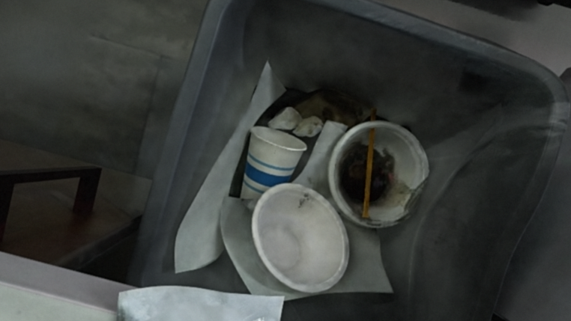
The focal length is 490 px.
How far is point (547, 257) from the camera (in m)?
0.59
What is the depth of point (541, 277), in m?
0.57
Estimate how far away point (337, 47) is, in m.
0.59
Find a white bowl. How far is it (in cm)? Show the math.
Position in the image: (300, 263)
Opposite edges: (260, 197), (340, 278)
Size in pixels = sqrt((340 - 260)^2 + (278 - 197)^2) = 114 px
Physical size ≈ 15.4 cm
Depth = focal length * physical size / size in pixels = 490 * 15.4 / 114 = 66.2 cm
